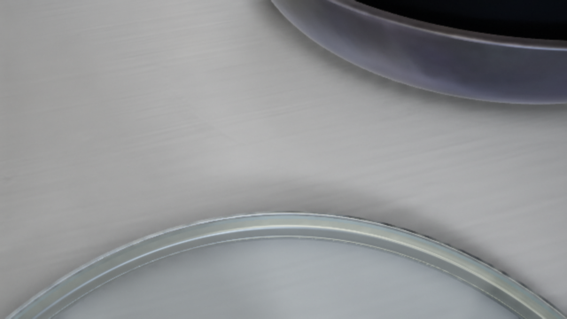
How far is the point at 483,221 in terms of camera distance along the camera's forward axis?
0.279 m

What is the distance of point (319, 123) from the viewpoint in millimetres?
323

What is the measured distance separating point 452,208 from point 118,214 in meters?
0.142

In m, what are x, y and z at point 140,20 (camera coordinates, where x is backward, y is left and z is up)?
(-0.386, 0.083, 0.080)

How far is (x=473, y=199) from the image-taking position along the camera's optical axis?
28.8cm

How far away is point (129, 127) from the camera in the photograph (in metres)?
0.320

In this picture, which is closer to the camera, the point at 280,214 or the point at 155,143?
the point at 280,214

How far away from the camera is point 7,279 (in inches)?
10.15

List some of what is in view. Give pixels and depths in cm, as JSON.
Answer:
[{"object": "dark frying pan", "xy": [489, 71], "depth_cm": 28.8}]

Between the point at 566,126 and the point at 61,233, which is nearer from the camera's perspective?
the point at 61,233

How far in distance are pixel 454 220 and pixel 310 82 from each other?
109 mm

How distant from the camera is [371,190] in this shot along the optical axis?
29.2 centimetres

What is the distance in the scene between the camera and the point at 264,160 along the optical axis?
0.998 feet

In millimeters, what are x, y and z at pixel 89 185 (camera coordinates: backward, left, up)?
(-293, 85, -12)

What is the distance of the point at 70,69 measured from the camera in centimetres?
35.3

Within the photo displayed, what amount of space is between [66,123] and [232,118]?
80mm

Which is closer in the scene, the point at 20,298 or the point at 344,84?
the point at 20,298

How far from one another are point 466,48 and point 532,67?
3.0 centimetres
